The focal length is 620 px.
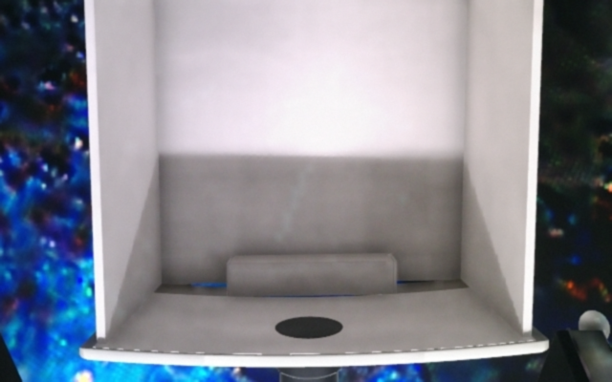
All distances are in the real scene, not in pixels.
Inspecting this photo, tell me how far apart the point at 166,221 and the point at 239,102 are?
0.067 metres

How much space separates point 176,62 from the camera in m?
0.293

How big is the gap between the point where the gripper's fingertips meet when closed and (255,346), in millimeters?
124

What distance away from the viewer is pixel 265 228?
0.301m

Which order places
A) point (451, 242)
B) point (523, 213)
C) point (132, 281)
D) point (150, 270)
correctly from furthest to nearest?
point (451, 242), point (150, 270), point (132, 281), point (523, 213)

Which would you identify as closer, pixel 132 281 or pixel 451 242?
pixel 132 281

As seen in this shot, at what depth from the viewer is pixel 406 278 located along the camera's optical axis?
0.998ft

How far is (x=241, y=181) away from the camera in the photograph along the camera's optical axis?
299 mm

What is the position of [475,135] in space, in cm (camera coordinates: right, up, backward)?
(7.5, 2.5, -27.7)

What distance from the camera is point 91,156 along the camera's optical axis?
0.212 m

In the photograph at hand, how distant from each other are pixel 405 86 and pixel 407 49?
1.7 centimetres

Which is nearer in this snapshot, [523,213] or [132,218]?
[523,213]

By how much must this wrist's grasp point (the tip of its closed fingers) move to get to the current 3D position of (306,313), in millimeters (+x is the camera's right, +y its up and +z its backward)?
(4, -34, -156)

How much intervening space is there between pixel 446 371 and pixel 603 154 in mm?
134

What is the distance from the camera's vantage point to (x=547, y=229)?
310 mm

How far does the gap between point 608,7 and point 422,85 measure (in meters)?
0.093

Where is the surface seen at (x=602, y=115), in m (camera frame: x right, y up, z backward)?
(0.145, 0.037, -0.305)

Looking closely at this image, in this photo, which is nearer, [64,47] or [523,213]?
[523,213]

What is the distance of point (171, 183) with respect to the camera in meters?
0.299

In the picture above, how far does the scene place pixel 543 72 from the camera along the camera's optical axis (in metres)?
0.302

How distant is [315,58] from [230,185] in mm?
72

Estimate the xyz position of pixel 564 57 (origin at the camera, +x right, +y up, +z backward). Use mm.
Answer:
(125, 64, -302)

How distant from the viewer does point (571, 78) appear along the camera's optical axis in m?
0.303

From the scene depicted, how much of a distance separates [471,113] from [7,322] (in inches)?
9.78

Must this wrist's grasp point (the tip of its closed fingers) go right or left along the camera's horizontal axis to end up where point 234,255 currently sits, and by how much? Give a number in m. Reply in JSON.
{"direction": "left", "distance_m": 0.031}

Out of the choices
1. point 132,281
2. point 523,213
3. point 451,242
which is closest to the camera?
point 523,213

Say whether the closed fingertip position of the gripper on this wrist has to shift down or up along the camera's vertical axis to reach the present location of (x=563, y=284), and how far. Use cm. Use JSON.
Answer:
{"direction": "down", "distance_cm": 2.9}
